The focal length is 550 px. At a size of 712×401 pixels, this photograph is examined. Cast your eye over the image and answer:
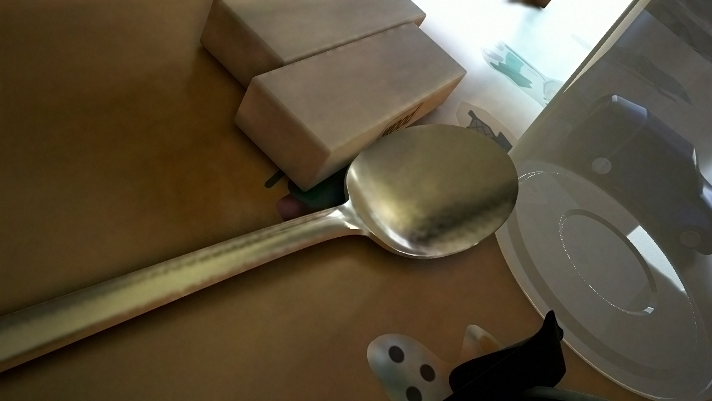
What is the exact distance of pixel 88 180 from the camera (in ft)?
0.334

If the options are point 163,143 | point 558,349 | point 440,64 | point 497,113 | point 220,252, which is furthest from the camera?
point 497,113

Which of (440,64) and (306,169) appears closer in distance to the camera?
(306,169)

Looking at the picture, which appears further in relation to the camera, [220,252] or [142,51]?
[142,51]

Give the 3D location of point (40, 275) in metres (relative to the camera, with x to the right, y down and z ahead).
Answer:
(-0.051, 0.012, 0.087)

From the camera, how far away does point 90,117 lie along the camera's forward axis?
111 millimetres

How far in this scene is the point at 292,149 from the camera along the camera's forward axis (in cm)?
12.1

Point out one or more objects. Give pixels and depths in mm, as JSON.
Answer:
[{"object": "metal spoon", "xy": [435, 180], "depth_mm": 143}, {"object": "wooden block", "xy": [394, 68], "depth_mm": 150}]

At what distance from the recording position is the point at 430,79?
15.6cm

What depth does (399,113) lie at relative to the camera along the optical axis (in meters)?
0.139

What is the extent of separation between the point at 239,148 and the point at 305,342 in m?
0.048

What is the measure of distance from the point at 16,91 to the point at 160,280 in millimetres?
52

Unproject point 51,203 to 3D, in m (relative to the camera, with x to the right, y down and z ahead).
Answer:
(-0.053, 0.000, 0.096)

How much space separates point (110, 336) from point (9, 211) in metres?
0.028

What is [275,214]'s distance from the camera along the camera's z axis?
118mm

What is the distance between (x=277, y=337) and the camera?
10.0cm

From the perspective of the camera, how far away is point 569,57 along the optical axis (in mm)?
269

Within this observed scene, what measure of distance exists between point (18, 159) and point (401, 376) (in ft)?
0.269
